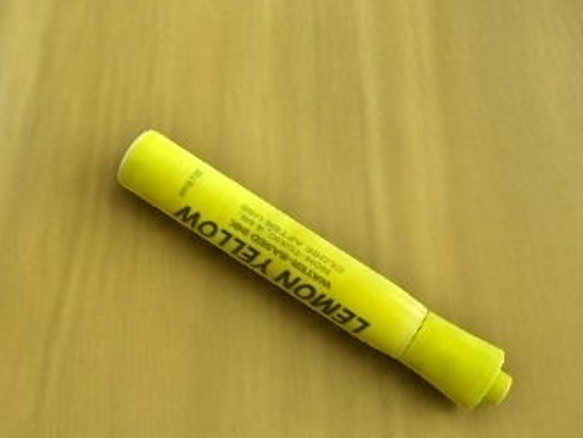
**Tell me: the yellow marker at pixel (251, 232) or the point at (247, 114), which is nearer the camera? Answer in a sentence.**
Pretty sure it's the yellow marker at pixel (251, 232).

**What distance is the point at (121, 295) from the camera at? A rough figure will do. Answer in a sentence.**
The point at (121, 295) sits about 19 cm away.

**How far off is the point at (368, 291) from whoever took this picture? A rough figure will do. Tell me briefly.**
Around 19 cm.

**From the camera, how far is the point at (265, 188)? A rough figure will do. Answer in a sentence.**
It's 22 cm away.

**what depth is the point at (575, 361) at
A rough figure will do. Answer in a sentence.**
It's about 21 cm away.

